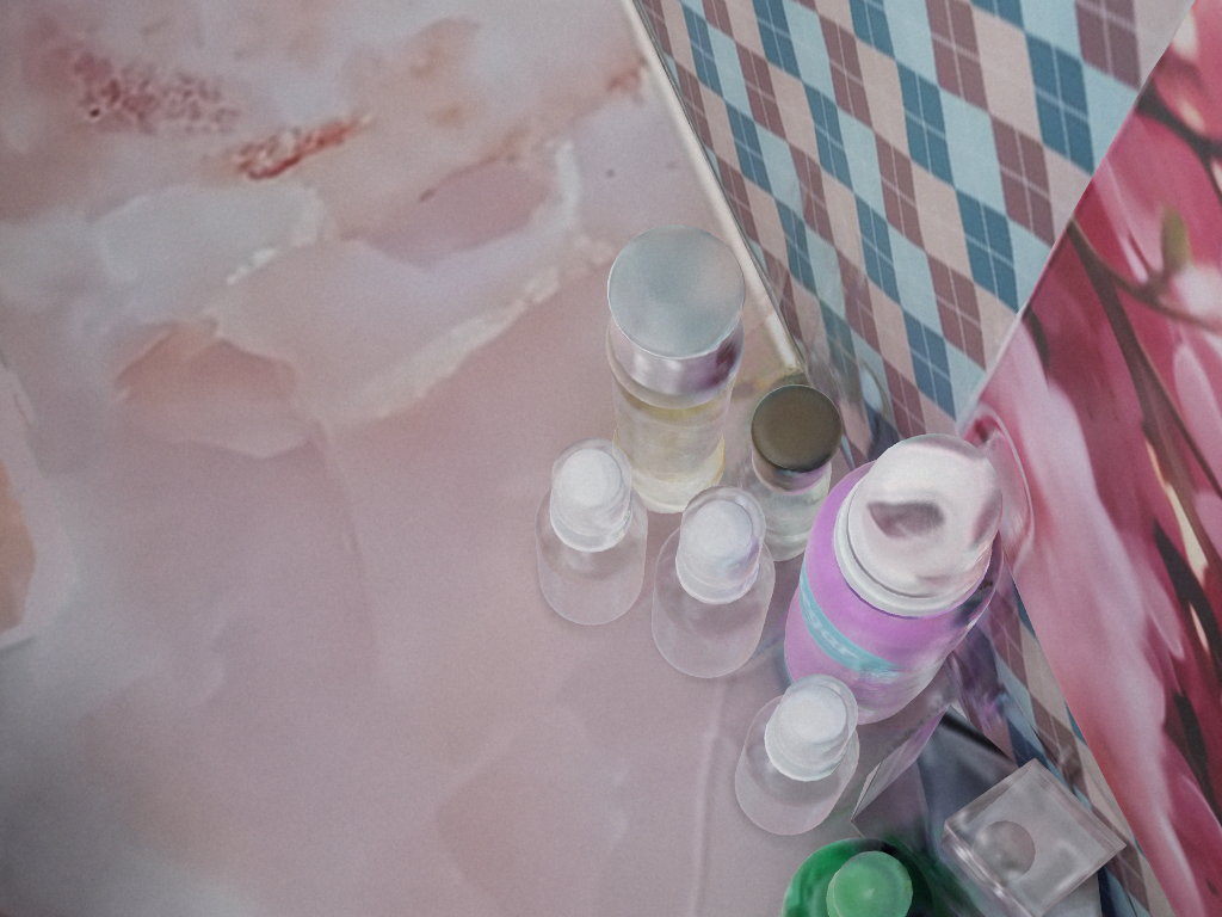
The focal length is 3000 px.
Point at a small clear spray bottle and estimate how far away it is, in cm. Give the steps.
Position in the image: (693, 609)
Endpoints: (655, 569), (773, 593)
Size in pixels = √((773 − 655)² + (593 − 569)²) = 120 px
True size ≈ 3.0 cm
Depth = focal length × true size / size in pixels = 3000 × 3.0 / 120 = 75.0 cm
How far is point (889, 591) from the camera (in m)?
0.668
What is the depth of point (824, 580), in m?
0.689
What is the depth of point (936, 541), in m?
0.640
